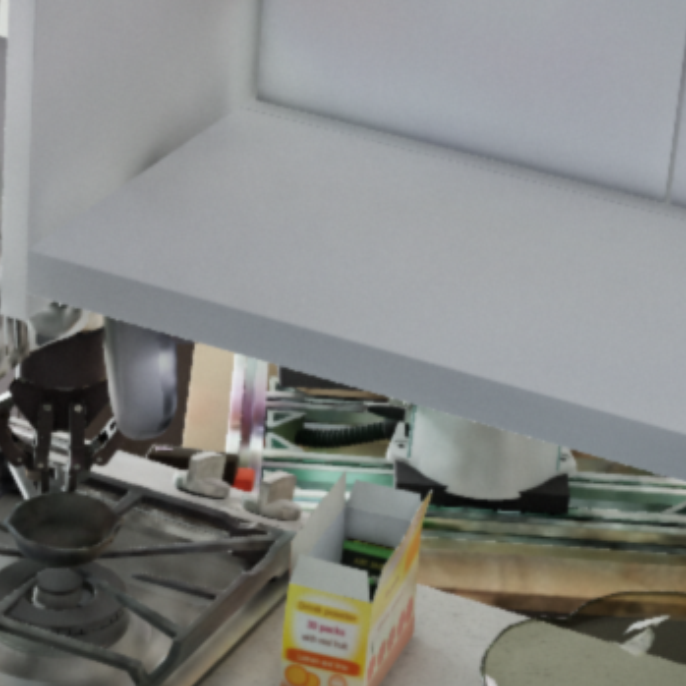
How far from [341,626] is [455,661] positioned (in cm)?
15.3

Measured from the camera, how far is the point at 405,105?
2.090 m

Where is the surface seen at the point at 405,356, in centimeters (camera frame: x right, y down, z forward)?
(3.6, 0.8, 180.1)

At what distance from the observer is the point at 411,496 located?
2522mm

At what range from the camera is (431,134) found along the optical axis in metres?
2.090

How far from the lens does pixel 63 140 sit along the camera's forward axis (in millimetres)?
1899

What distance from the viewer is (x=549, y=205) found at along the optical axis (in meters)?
2.013

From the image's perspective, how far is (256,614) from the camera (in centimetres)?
257.8

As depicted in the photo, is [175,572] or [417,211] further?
[175,572]

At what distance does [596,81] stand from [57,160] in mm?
365

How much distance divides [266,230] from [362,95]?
196mm

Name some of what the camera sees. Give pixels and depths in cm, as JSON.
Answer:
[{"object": "small black skillet", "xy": [79, 517], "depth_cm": 259.3}, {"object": "cardboard box", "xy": [327, 657], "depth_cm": 244.6}, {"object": "range knob", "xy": [278, 492], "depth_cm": 270.4}]

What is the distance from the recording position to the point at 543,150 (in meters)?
2.058

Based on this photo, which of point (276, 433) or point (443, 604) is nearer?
point (443, 604)

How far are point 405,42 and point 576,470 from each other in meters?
1.192

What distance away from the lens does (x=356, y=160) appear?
2.055 metres

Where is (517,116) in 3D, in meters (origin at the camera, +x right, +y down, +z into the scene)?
(0.116, -0.149, 2.057)

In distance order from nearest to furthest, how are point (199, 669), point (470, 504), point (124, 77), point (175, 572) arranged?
point (124, 77) < point (199, 669) < point (175, 572) < point (470, 504)
